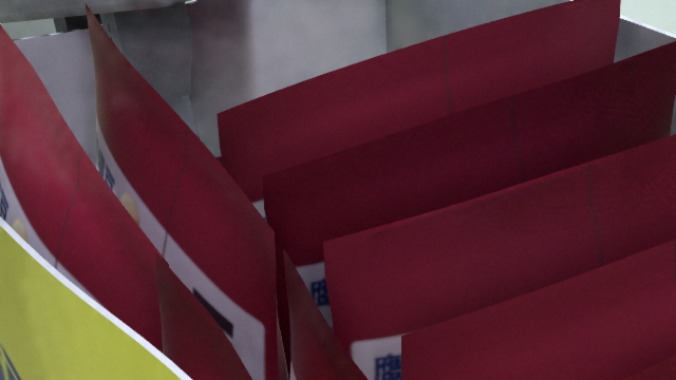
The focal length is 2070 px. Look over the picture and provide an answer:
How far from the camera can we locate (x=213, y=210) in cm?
43.4

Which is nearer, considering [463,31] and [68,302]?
[68,302]

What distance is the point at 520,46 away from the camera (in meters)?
0.484

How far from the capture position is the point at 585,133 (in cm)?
46.1

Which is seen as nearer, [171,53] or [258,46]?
[171,53]

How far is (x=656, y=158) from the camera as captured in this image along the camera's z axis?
43.3 centimetres

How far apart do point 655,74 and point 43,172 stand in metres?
0.138

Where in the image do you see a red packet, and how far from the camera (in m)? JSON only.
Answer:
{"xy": [310, 327], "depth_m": 0.399}

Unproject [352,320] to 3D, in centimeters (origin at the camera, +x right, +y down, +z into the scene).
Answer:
(0.3, 2.6, 41.4)

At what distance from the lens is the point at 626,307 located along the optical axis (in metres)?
0.400

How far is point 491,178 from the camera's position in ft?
1.481

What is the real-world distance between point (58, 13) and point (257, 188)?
16.1 cm

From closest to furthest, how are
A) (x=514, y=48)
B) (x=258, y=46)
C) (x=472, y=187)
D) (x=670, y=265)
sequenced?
(x=670, y=265)
(x=472, y=187)
(x=514, y=48)
(x=258, y=46)

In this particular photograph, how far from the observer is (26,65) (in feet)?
1.515

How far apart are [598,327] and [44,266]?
4.25 inches

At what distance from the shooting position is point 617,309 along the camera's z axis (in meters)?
0.399

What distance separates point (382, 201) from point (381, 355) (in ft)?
0.125

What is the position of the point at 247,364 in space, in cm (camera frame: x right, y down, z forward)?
(-1.9, 3.6, 43.1)
